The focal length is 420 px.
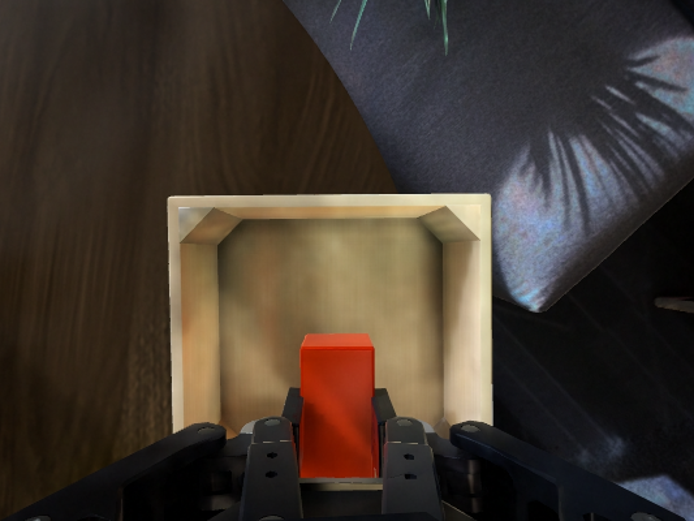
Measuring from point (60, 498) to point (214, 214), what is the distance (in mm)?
113

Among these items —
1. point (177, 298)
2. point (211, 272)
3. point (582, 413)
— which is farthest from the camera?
point (582, 413)

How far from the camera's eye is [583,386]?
1.320 metres

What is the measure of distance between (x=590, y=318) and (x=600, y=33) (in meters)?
0.806

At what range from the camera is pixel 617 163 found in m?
0.897

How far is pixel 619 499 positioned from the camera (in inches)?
3.55

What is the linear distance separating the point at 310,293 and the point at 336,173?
0.067m

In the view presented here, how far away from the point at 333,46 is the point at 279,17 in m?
0.716

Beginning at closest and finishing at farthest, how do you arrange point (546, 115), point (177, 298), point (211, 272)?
point (177, 298)
point (211, 272)
point (546, 115)

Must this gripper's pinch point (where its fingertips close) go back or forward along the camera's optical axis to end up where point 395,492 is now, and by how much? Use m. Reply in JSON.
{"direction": "back", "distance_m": 0.090}

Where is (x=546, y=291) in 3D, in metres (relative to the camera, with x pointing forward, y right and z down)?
(0.925, 0.429, 0.066)

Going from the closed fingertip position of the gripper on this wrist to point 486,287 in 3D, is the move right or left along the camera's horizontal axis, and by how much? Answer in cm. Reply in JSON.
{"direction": "right", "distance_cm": 6.1}

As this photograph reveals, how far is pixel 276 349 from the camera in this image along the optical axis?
0.229m

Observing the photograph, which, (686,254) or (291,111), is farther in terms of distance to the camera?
(686,254)

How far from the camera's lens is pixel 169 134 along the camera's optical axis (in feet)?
0.748

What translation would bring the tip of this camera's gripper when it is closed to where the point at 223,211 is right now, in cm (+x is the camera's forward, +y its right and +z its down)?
(1.0, -5.1, -8.4)

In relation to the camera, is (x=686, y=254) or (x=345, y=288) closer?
(x=345, y=288)

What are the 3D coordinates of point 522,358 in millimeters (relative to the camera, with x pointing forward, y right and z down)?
(1310, 536, 301)

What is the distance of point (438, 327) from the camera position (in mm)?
232

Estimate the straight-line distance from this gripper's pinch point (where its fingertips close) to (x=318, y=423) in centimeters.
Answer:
1.5

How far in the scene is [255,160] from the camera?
0.756ft

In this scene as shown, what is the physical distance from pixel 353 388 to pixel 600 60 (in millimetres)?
1004

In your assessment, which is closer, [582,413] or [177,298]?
[177,298]

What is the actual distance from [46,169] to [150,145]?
58 millimetres

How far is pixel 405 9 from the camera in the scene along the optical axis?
868 mm

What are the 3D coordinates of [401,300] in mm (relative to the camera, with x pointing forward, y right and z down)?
(231, 30, 22)

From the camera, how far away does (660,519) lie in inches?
3.31
